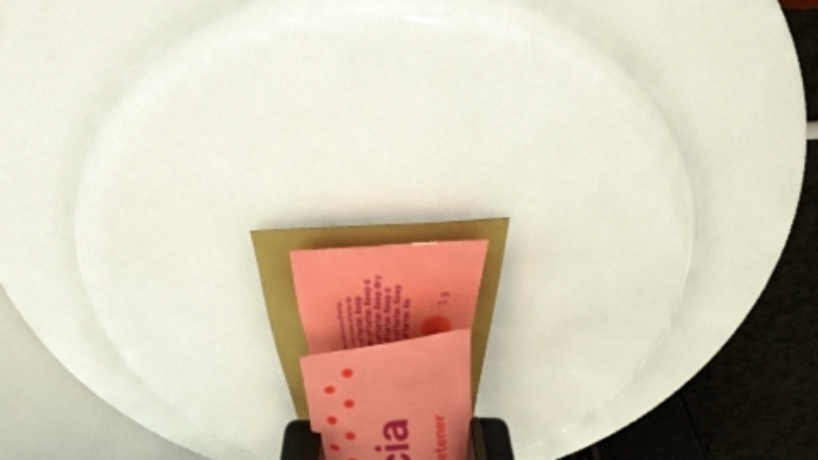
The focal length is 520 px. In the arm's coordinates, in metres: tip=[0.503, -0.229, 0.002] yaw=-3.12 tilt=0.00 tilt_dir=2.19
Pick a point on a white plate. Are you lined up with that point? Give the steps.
White plate: pixel (155, 84)
Where the gripper would land: (394, 392)
Offset right in the image ≈ -0.041 m
Offset up in the image ≈ 0.067 m
Image right, in the arm's axes = (cos(yaw), sin(yaw)) = (cos(-3.12), sin(-3.12)) = (-1.000, -0.022)
Image up, in the arm's axes = (-sin(yaw), cos(yaw)) = (0.022, -1.000)
Move = offset right * image right + offset up * image up = -0.041 * (-1.000, -0.022) + 0.067 * (0.022, -1.000) = (0.042, -0.066) m
New position = tip + move = (0.503, -0.229) + (0.042, -0.066) = (0.545, -0.295) m
Length of the move = sqrt(0.042^2 + (-0.066)^2) = 0.078 m
Lined up (within 0.02 m)? 0.078 >= 0.02, so no
